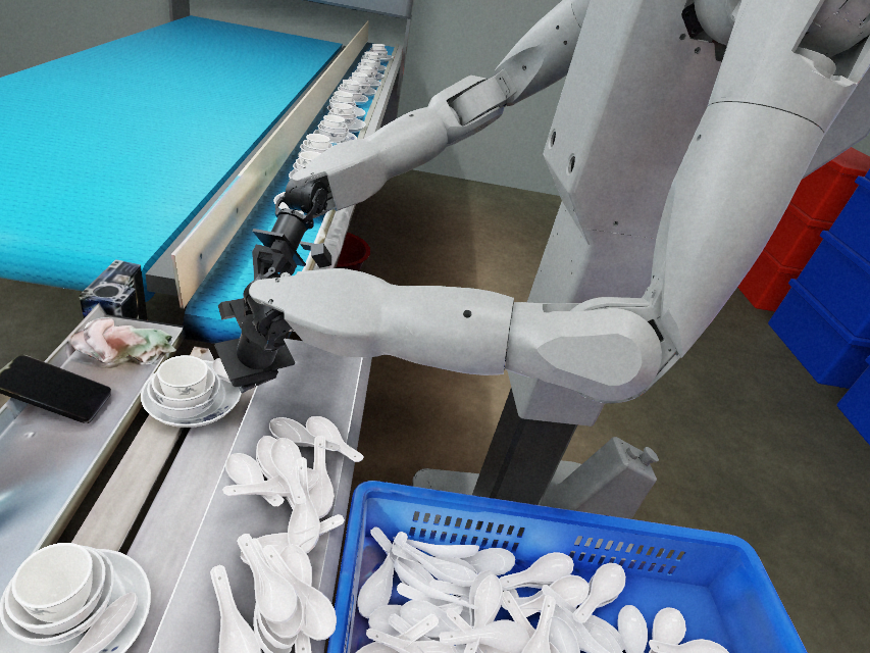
closer one? the spoon @ (261,486) / the pink-green crumpled cloth @ (156,345)
=> When the spoon @ (261,486) and the pink-green crumpled cloth @ (156,345) are compared by distance to the camera, the closer is the spoon.
Need the black phone's length. Measure in mm.
=> At its longest, the black phone measures roughly 154 millimeters.
What is the distance between the camera and the black phone? Measure in mm.
=> The black phone has a depth from the camera of 845 millimeters.
